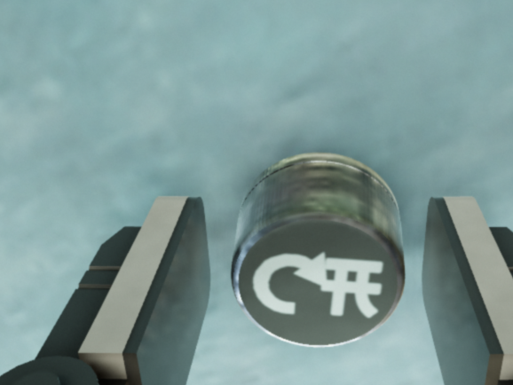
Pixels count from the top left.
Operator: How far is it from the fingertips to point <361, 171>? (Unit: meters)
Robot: 0.02 meters
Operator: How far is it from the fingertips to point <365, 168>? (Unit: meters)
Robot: 0.02 meters
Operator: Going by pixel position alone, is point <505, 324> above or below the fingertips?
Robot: Below
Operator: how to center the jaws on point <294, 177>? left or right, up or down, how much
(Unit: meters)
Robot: Left by 0.00 meters, up by 0.01 meters
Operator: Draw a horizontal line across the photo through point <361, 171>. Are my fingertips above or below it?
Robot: Below
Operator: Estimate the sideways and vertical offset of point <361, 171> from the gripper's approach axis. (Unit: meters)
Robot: Right by 0.01 meters, up by 0.01 meters
